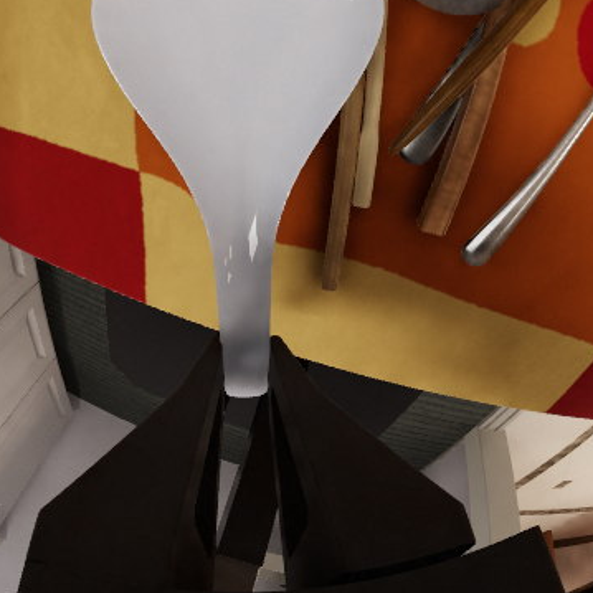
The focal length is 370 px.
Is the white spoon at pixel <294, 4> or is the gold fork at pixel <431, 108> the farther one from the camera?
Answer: The more distant is the gold fork.
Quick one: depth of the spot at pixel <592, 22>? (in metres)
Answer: I'd estimate 0.076 m.
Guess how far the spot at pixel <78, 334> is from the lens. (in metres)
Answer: The camera is 1.133 m from the spot at pixel <78, 334>.
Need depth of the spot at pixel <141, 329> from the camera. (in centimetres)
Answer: The depth is 64.8 cm.
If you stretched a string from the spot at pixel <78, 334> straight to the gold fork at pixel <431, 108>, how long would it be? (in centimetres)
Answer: Approximately 132.5 cm.
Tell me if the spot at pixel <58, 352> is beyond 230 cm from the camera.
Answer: nope
